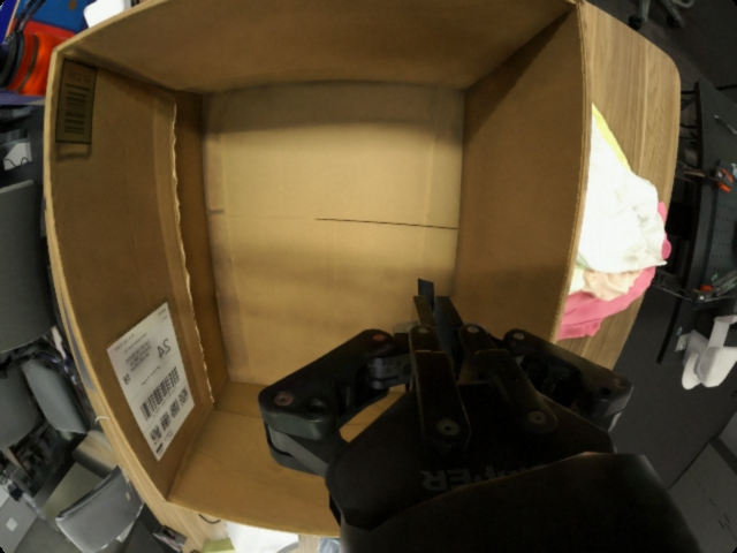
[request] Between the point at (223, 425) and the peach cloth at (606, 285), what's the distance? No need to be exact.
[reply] 57 centimeters
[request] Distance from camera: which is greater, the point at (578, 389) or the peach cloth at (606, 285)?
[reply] The peach cloth at (606, 285)
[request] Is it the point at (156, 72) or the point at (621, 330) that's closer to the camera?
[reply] The point at (156, 72)
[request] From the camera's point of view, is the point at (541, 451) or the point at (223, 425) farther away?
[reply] The point at (223, 425)
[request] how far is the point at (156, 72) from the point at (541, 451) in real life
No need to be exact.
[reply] 36 centimeters
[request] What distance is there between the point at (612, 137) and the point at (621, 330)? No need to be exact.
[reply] 35 centimeters
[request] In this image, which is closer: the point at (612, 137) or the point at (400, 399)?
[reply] The point at (400, 399)
